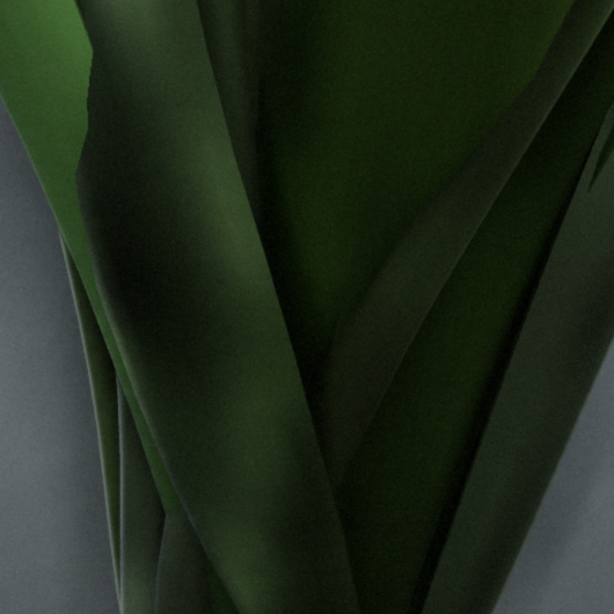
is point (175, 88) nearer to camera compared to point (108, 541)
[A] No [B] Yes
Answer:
B
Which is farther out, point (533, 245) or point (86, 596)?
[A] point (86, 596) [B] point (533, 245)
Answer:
A
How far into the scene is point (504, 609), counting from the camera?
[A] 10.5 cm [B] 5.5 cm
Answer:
A
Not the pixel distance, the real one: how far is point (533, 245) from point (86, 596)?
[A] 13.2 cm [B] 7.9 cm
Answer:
B
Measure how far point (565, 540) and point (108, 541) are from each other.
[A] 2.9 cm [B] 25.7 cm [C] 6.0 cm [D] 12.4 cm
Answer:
C
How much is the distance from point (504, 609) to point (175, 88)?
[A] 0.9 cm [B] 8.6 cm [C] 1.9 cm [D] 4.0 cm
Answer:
B
